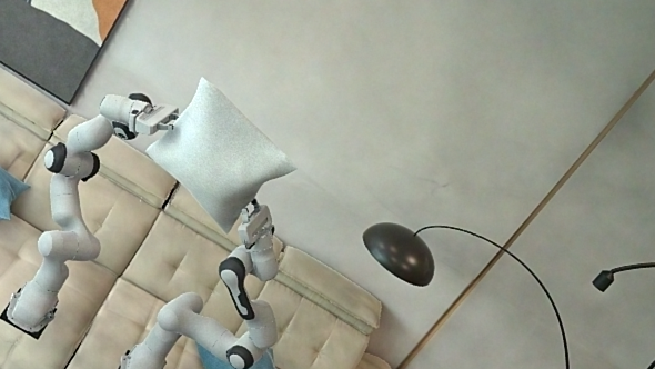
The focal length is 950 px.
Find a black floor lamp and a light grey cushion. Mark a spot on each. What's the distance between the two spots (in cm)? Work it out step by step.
Black floor lamp: at (393, 257), depth ≈ 419.3 cm
Light grey cushion: at (230, 153), depth ≈ 320.2 cm
Offset in the image plane ≈ 73.6 cm
Depth offset = 419.3 − 320.2 = 99.1 cm
Total distance = √(offset in the image plane² + depth offset²) = √(73.6² + 99.1²) = 123.4 cm
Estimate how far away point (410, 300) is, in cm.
483.3
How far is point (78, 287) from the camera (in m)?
4.164
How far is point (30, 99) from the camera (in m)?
4.357
